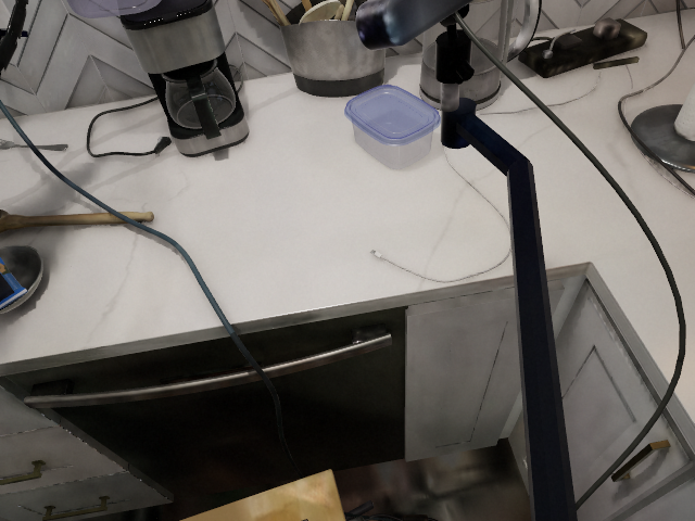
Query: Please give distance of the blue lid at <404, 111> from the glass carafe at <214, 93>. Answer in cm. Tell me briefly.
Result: The distance is about 33.5 cm.
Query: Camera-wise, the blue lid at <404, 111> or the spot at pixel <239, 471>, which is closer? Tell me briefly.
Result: The blue lid at <404, 111> is closest.
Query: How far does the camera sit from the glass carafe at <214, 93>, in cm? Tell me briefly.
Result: I'd say 85.2 cm.
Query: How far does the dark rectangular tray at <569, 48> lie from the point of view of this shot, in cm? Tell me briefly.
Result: The depth is 96.9 cm.
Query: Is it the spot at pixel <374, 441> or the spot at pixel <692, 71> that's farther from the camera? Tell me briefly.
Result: I'd go with the spot at pixel <374, 441>.
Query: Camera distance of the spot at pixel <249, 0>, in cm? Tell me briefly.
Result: 94.7 cm, roughly.
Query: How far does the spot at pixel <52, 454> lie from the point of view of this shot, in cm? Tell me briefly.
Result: Depth: 93.7 cm.
